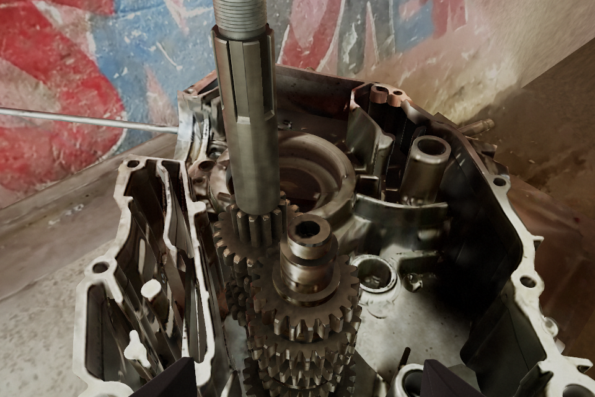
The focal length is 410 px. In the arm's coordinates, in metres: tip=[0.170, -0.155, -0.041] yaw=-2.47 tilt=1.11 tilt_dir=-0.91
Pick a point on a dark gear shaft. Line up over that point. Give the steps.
Dark gear shaft: at (301, 319)
Spot straight below the gripper: below the image
Gap right in the image ≈ -0.002 m
Gap up in the image ≈ 0.030 m
Image right, in the arm's axes = (cos(yaw), sin(yaw)) = (cos(-2.47), sin(-2.47)) = (-0.783, -0.622)
Image up, in the arm's axes = (-sin(yaw), cos(yaw)) = (0.622, -0.783)
Move = gap right · image right + gap up · image up = -0.002 · (-0.783, -0.622) + 0.030 · (0.622, -0.783) = (0.020, -0.022) m
Goal = tip + move = (0.170, -0.155) + (0.020, -0.022) = (0.190, -0.177) m
Distance to move = √(0.020² + (-0.022)²) = 0.030 m
Lined up already (within 0.02 m)? 0.030 ≥ 0.02, so no
